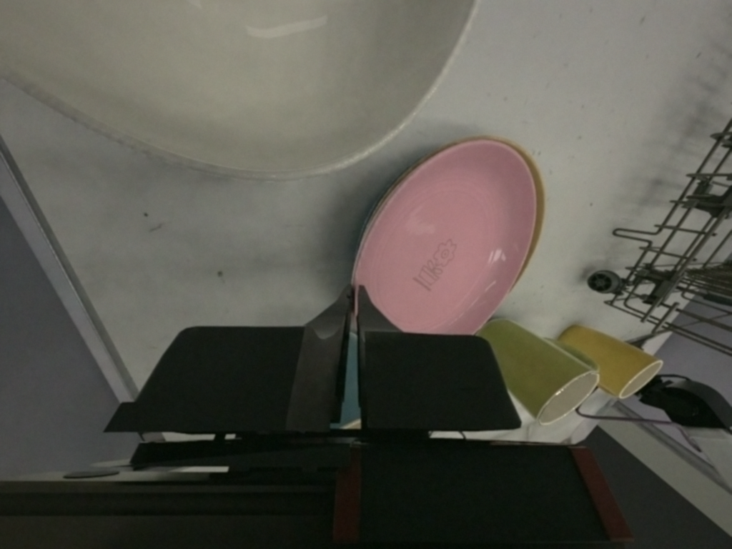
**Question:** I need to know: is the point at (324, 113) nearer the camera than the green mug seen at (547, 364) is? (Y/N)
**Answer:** Y

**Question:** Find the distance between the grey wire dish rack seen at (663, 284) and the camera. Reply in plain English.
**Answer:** I'd say 10.1 inches.

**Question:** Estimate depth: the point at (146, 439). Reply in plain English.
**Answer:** Close to 9.3 inches.

